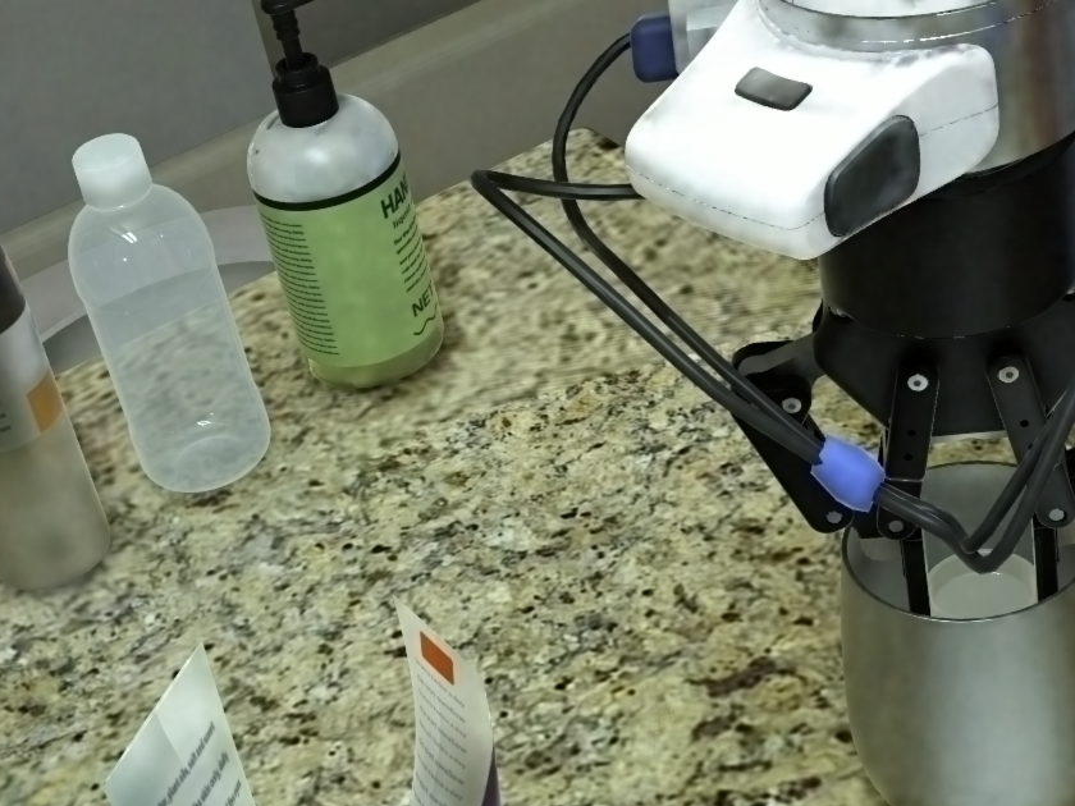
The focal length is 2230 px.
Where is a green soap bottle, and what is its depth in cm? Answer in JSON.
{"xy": [389, 302], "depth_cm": 99.4}
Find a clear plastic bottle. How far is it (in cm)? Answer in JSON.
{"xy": [181, 355], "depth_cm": 93.6}
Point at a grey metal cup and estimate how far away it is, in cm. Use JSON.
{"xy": [957, 769], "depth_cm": 69.4}
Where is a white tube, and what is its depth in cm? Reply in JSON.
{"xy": [191, 784], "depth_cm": 63.4}
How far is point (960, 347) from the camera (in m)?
0.639
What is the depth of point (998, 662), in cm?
66.8
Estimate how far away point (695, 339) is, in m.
0.592
